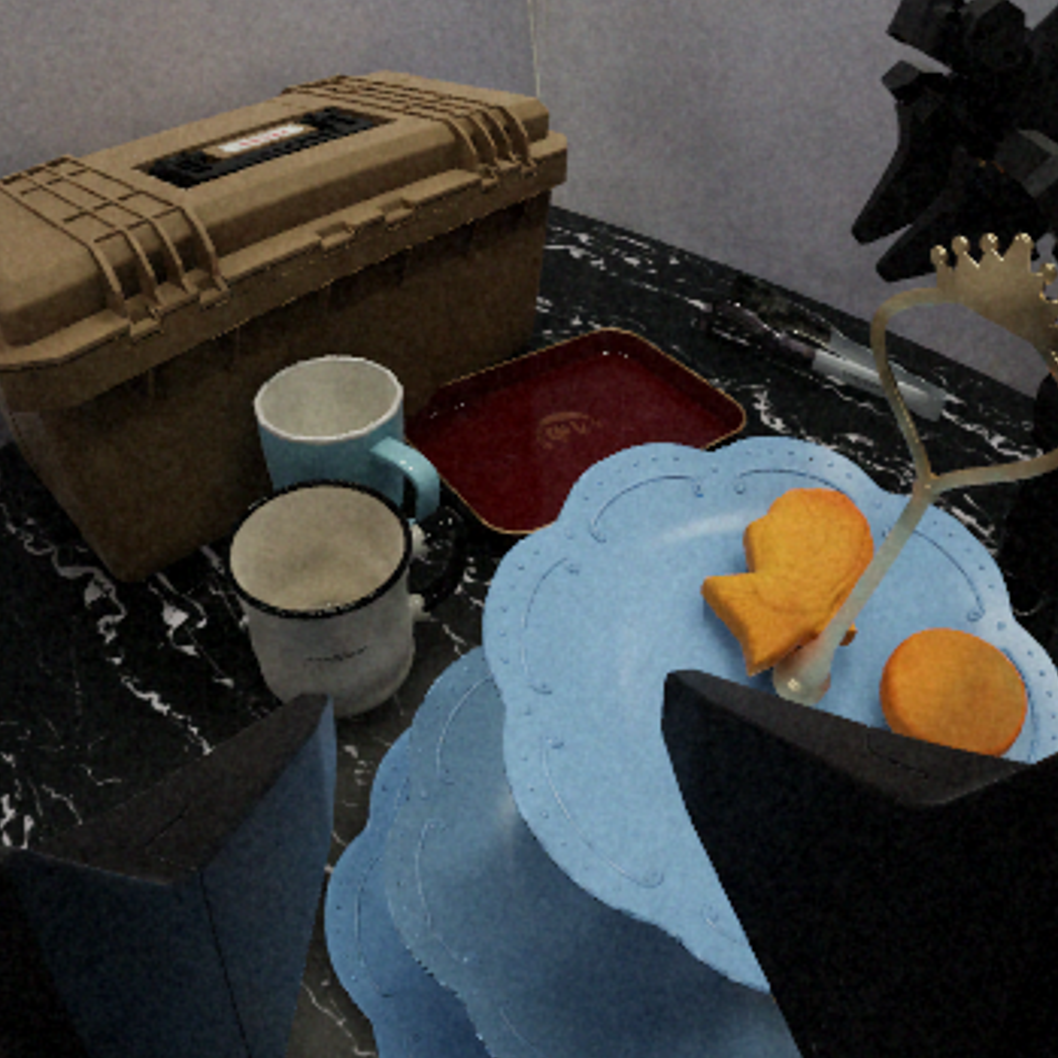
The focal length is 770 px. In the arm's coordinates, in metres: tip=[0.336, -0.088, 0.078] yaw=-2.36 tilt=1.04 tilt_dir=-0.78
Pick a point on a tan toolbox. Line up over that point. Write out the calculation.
Tan toolbox: pixel (347, 228)
Going straight down, the gripper lands at: (473, 961)
Gap right in the picture ~ -0.047 m
Gap up in the picture ~ 0.360 m
Picture right, in the arm's axes = (cos(yaw), sin(yaw)) = (cos(-2.36), sin(-2.36)) = (-0.710, -0.704)
Picture up, in the arm's axes = (-sin(yaw), cos(yaw)) = (0.704, -0.710)
Move = gap right * picture right + gap up * picture up = -0.047 * (-0.710, -0.704) + 0.360 * (0.704, -0.710) = (0.287, -0.223) m
New position = tip + move = (0.336, -0.088) + (0.287, -0.223) = (0.623, -0.311) m
Distance to move = sqrt(0.287**2 + (-0.223)**2) = 0.363 m
Already lined up (within 0.02 m)? 0.363 >= 0.02, so no
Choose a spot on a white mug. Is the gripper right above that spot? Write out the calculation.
White mug: pixel (322, 595)
Going straight down, the gripper lands at: (473, 961)
Gap right in the picture ~ -0.069 m
Gap up in the picture ~ 0.234 m
Picture right, in the arm's axes = (cos(yaw), sin(yaw)) = (cos(-2.36), sin(-2.36)) = (-0.710, -0.704)
Picture up, in the arm's axes = (-sin(yaw), cos(yaw)) = (0.704, -0.710)
Move = gap right * picture right + gap up * picture up = -0.069 * (-0.710, -0.704) + 0.234 * (0.704, -0.710) = (0.214, -0.118) m
New position = tip + move = (0.336, -0.088) + (0.214, -0.118) = (0.550, -0.206) m
Distance to move = sqrt(0.214**2 + (-0.118)**2) = 0.244 m
Lined up (within 0.02 m)? 0.244 >= 0.02, so no
